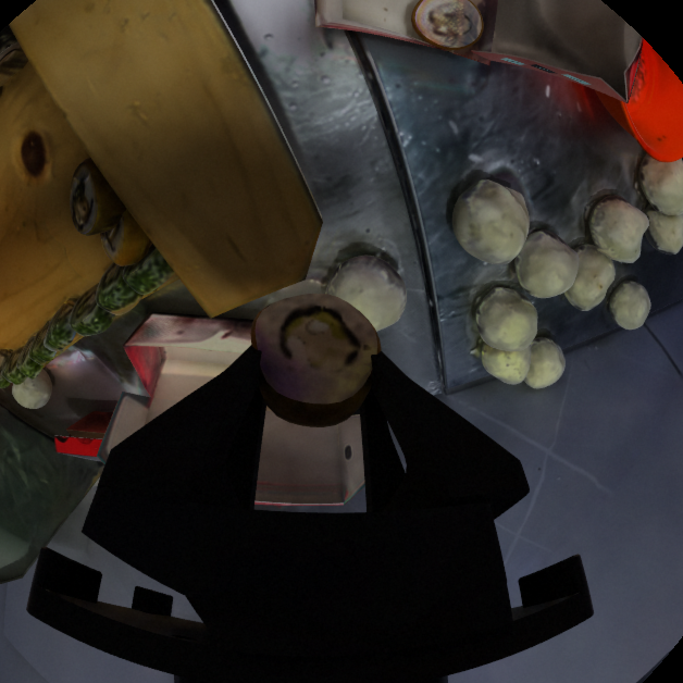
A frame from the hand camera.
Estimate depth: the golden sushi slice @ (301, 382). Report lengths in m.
0.094 m.
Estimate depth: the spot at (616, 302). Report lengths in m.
0.316 m.
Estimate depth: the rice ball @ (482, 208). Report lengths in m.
0.203 m.
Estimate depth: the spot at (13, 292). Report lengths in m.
0.164 m.
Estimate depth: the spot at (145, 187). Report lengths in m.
0.120 m.
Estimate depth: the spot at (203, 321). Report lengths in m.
0.286 m.
